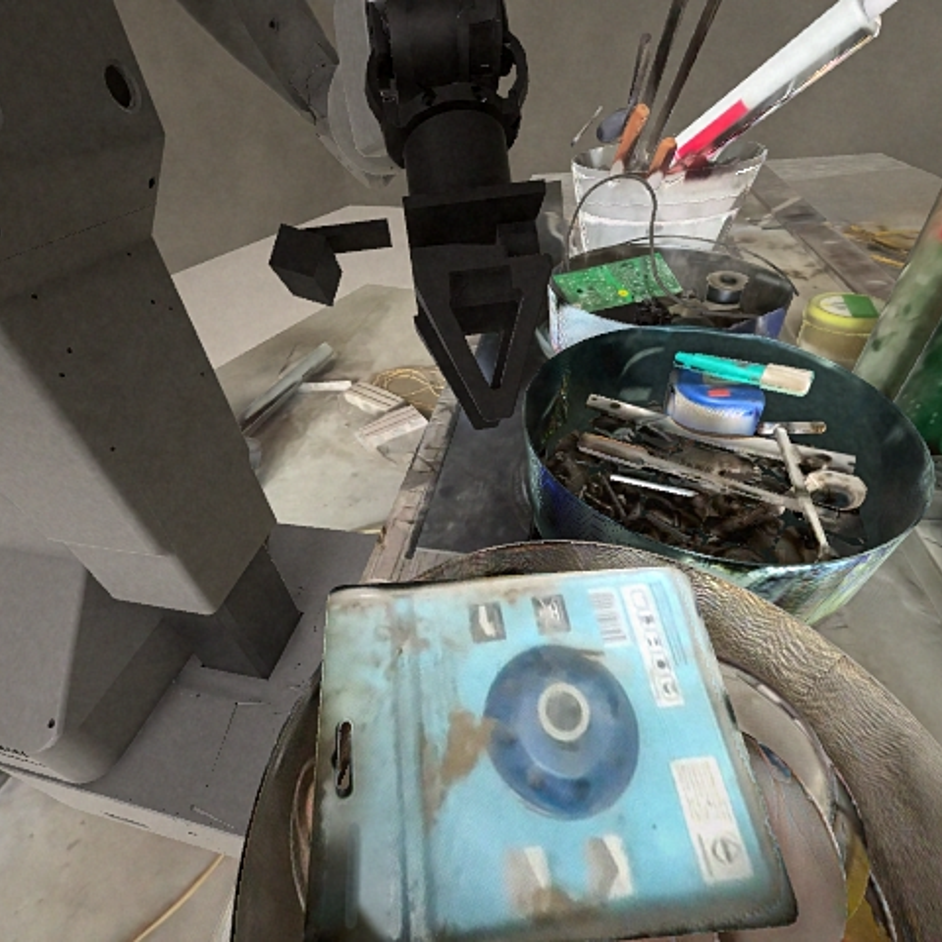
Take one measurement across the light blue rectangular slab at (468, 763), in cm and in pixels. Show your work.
Actual size ≈ 20.4 cm
Opposite edges: (314, 772), (745, 747)
Size in pixels = sqrt((745 - 314)^2 + (772 - 747)^2) = 432 px
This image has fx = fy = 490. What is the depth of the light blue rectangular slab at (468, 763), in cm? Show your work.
Depth = focal length * actual size / size in pixels = 490 * 20.4 / 432 = 23.1 cm
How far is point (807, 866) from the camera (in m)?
0.211
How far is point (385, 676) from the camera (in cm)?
25.0
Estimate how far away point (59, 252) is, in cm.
37.5
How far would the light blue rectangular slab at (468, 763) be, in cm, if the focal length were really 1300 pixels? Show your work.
Depth = focal length * actual size / size in pixels = 1300 * 20.4 / 432 = 61.4 cm
